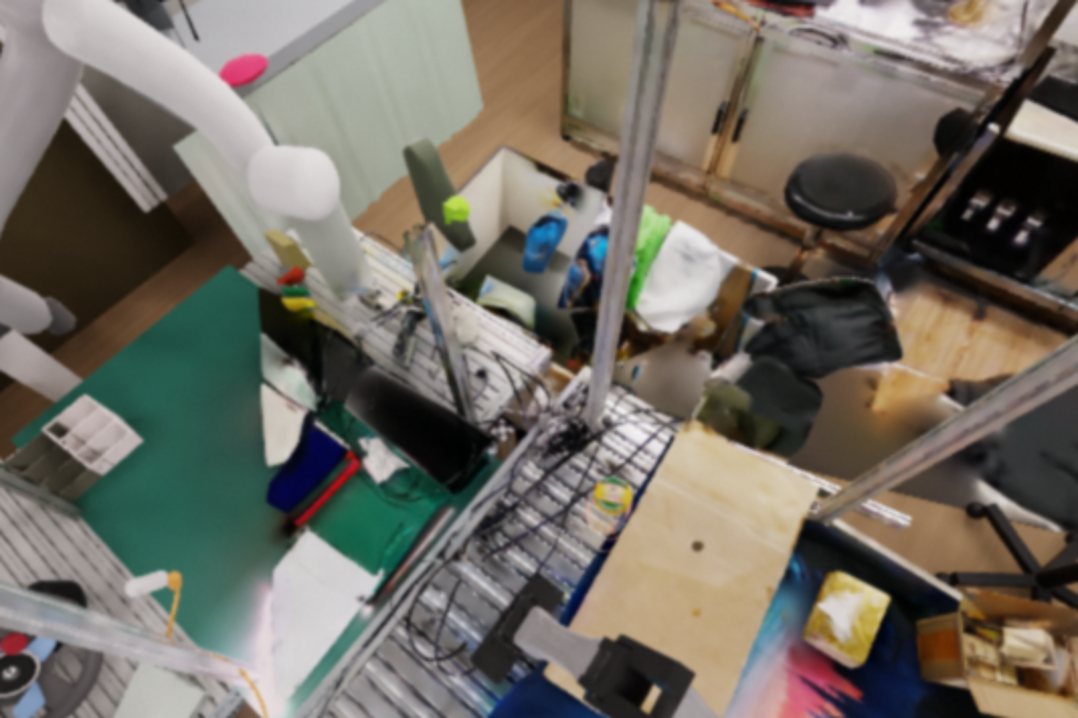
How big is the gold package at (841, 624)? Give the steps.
Physical size: about 14.0 cm
Edges: (830, 654), (860, 580)
Size in pixels = sqrt((860 - 830)^2 + (654 - 580)^2) = 80 px
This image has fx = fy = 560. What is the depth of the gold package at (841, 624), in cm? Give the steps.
Depth = focal length * physical size / size in pixels = 560 * 14.0 / 80 = 98.0 cm
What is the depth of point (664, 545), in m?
1.073
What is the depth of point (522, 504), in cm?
114.2
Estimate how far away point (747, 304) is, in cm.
134.3
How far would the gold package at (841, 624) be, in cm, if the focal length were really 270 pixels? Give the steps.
Depth = focal length * physical size / size in pixels = 270 * 14.0 / 80 = 47.2 cm
